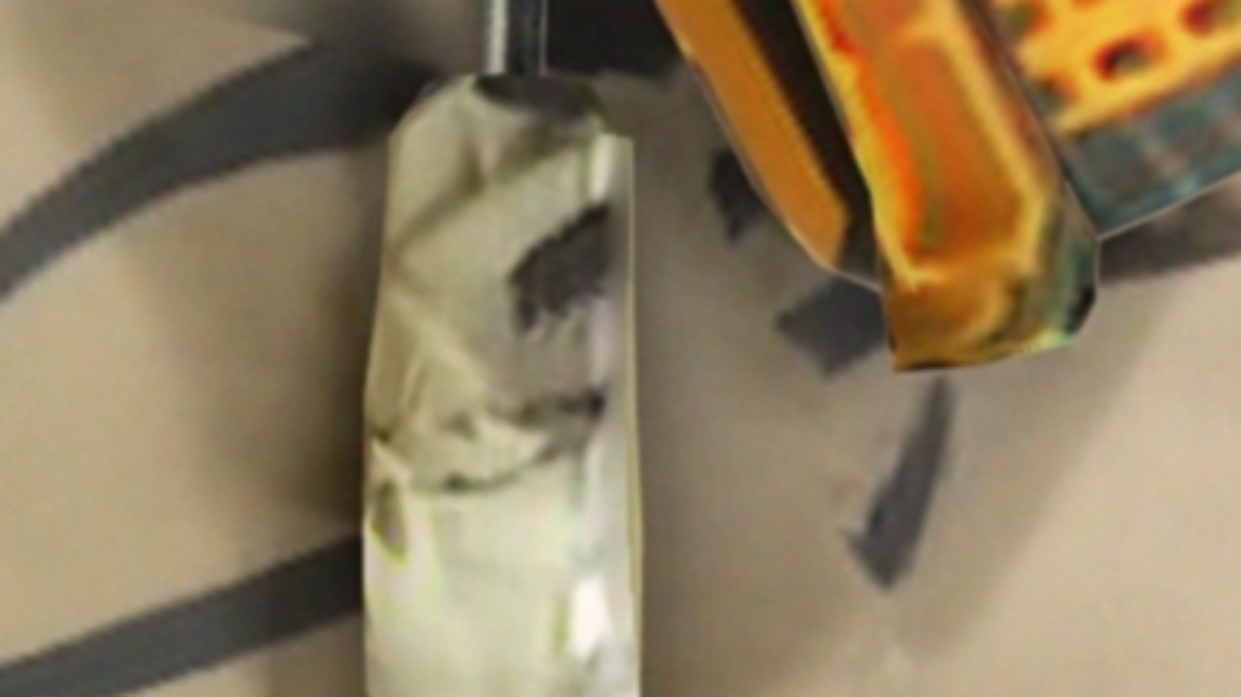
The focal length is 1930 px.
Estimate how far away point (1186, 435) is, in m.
0.23
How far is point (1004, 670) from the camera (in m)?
0.23
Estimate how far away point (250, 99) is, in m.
0.21
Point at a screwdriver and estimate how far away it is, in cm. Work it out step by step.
Position in the image: (525, 547)
Opposite edges: (373, 330), (633, 330)
Apparent size = 633 − 373 = 260 px
Real size ≈ 2.7 cm
Distance from the camera = focal length × real size / apparent size = 1930 × 2.7 / 260 = 20.0 cm
